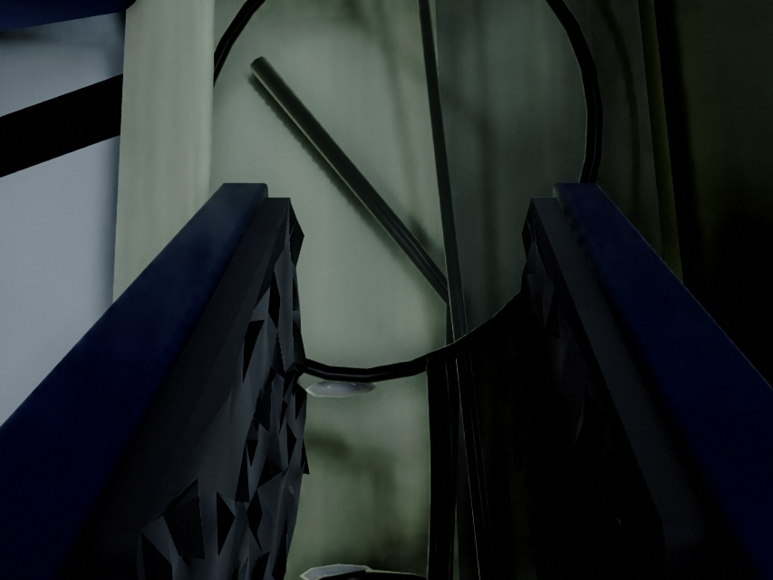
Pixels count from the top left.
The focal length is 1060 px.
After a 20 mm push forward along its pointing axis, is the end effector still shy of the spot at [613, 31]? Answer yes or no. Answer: Yes.
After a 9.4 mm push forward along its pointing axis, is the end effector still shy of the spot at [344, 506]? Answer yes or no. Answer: Yes.
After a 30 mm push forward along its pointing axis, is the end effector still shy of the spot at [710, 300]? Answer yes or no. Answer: No.
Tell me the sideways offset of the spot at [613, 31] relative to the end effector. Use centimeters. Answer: Best guess: 2.3 cm to the right.
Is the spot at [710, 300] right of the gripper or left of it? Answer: Easy: right.
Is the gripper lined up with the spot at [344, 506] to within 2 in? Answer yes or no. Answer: Yes.
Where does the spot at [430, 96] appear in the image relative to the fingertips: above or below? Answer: The spot at [430, 96] appears above the fingertips in the image.
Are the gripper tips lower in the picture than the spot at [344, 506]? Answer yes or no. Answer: No.
